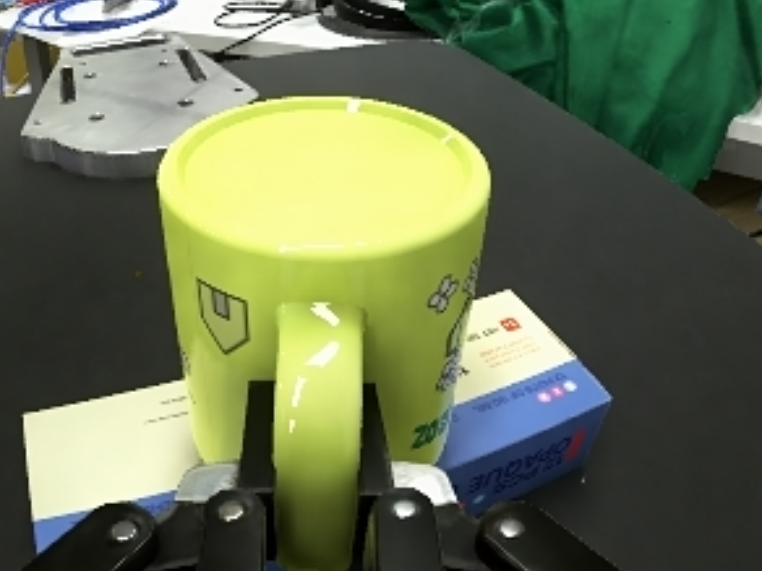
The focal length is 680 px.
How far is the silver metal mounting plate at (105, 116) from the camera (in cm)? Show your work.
Physical size ≈ 18.4 cm
Edges: (26, 122), (255, 89)
Size in the image = √((255 − 26)² + (122 − 89)²) = 231 px
Distance from the camera = focal length × physical size ÷ size in the image = 680 × 18.4 ÷ 231 = 54.2 cm
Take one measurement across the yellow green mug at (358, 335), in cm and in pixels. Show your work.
Physical size ≈ 7.5 cm
Edges: (177, 335), (467, 335)
Size in the image = 467 − 177 = 290 px
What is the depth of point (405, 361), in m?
0.154
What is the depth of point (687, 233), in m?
0.386
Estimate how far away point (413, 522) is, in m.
0.107
